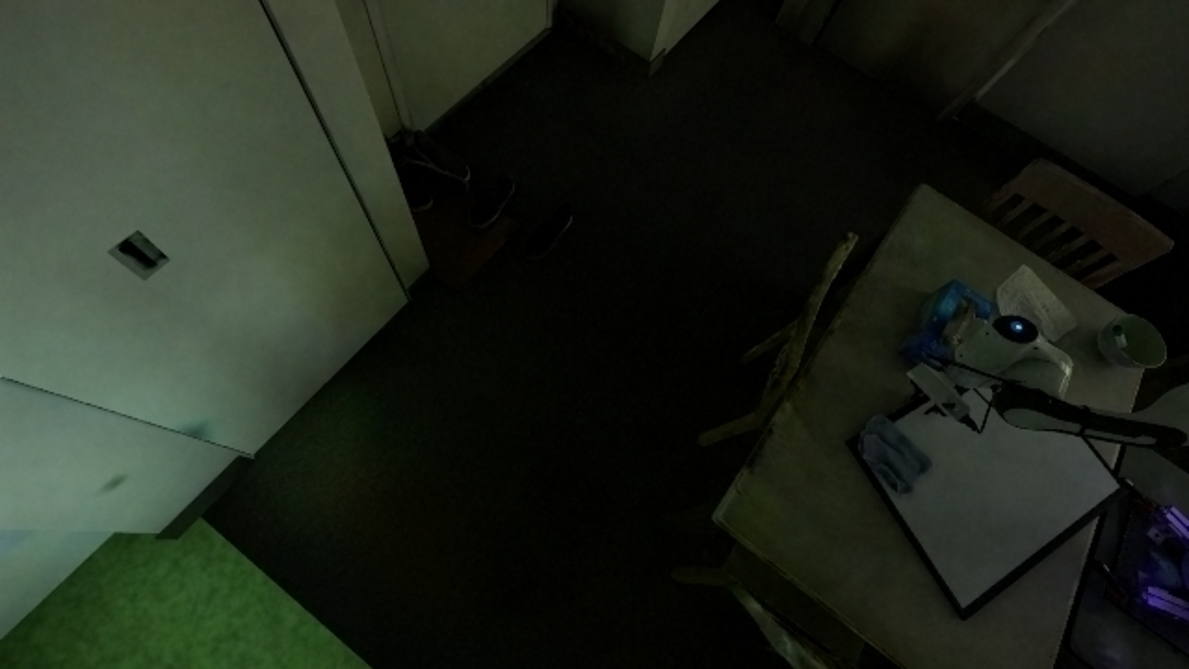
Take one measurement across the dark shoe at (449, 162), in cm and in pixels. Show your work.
True size ≈ 27.5 cm
Edges: (414, 139), (469, 175)
Size in pixels = √((469 − 414)² + (175 − 139)²) = 66 px
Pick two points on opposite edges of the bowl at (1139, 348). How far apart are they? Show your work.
True size ≈ 16.3 cm
Edges: (1098, 341), (1162, 341)
Size in pixels = 1162 − 1098 = 64 px
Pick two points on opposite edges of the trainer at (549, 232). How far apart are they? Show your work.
True size ≈ 27.9 cm
Edges: (525, 257), (572, 210)
Size in pixels = √((572 − 525)² + (257 − 210)²) = 66 px
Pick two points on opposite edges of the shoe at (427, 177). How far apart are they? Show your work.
True size ≈ 28.6 cm
Edges: (401, 166), (465, 193)
Size in pixels = √((465 − 401)² + (193 − 166)²) = 69 px
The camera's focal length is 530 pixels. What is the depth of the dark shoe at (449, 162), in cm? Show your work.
Depth = focal length × true size ÷ size in pixels = 530 × 27.5 ÷ 66 = 220.8 cm
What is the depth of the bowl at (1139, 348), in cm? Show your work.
Depth = focal length × true size ÷ size in pixels = 530 × 16.3 ÷ 64 = 135.0 cm
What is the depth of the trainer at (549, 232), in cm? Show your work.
Depth = focal length × true size ÷ size in pixels = 530 × 27.9 ÷ 66 = 224.0 cm
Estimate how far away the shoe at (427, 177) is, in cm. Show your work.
Depth = focal length × true size ÷ size in pixels = 530 × 28.6 ÷ 69 = 219.7 cm
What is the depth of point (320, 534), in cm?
174.7
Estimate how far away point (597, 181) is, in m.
2.390
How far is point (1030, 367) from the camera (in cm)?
101.3
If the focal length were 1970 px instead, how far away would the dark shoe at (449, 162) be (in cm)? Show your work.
Depth = focal length × true size ÷ size in pixels = 1970 × 27.5 ÷ 66 = 820.8 cm
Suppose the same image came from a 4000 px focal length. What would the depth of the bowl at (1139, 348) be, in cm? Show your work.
Depth = focal length × true size ÷ size in pixels = 4000 × 16.3 ÷ 64 = 1018.8 cm
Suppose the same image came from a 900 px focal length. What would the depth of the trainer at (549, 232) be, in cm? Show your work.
Depth = focal length × true size ÷ size in pixels = 900 × 27.9 ÷ 66 = 380.5 cm
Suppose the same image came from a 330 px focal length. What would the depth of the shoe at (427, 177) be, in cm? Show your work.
Depth = focal length × true size ÷ size in pixels = 330 × 28.6 ÷ 69 = 136.8 cm
